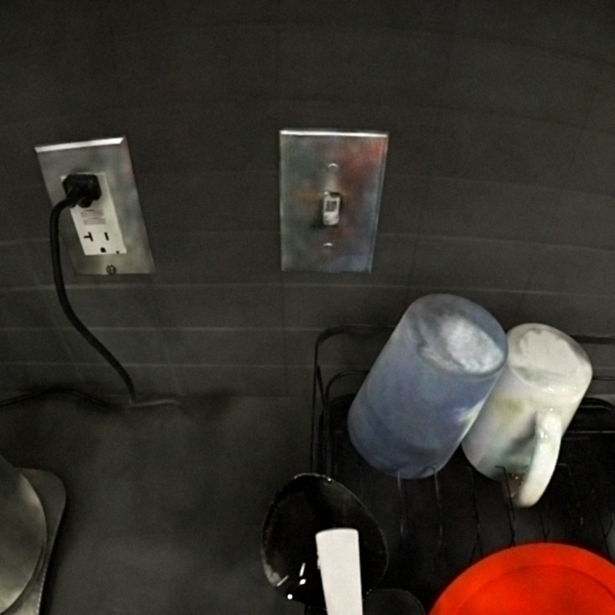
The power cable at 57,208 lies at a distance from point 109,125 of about 2.4 in.
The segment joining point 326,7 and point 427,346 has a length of 7.9 in.
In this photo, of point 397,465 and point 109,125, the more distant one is point 397,465.
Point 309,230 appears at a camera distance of 13.8 in.
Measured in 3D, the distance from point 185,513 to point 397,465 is 7.3 in.
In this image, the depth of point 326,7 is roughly 9.9 in.
